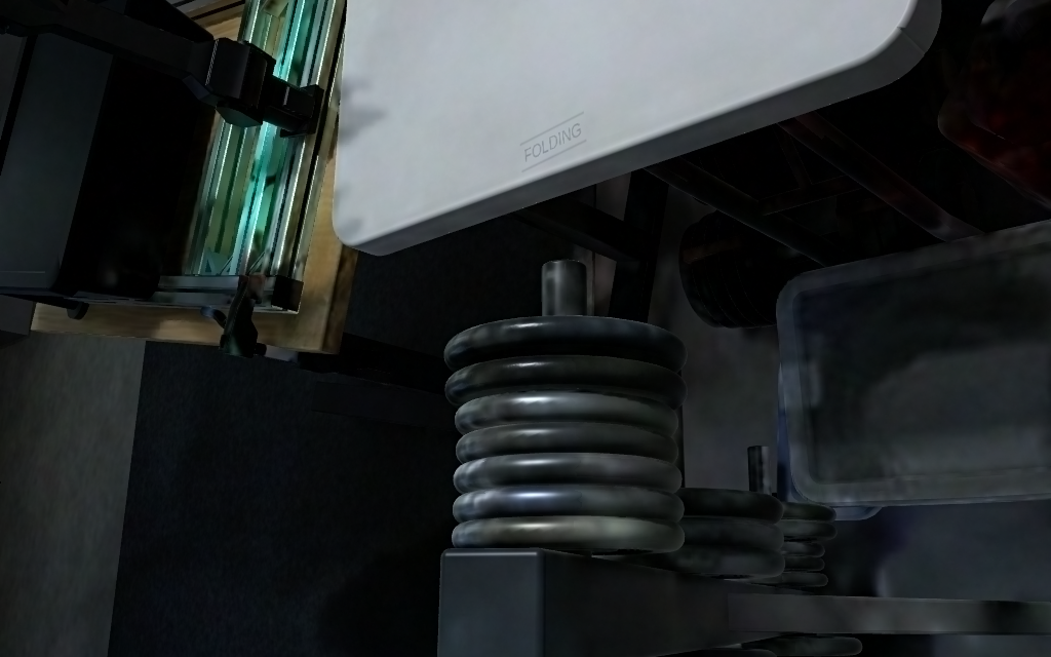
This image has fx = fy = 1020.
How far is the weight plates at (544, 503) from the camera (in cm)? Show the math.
Actual size ≈ 11.6 cm
Edge pixels: (453, 504), (683, 503)
Size in the image = √((683 − 453)² + (504 − 503)²) = 230 px
Distance from the camera = focal length × actual size ÷ size in the image = 1020 × 11.6 ÷ 230 = 51.4 cm
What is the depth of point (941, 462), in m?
1.066
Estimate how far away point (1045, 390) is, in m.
1.009
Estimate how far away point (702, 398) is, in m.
1.727
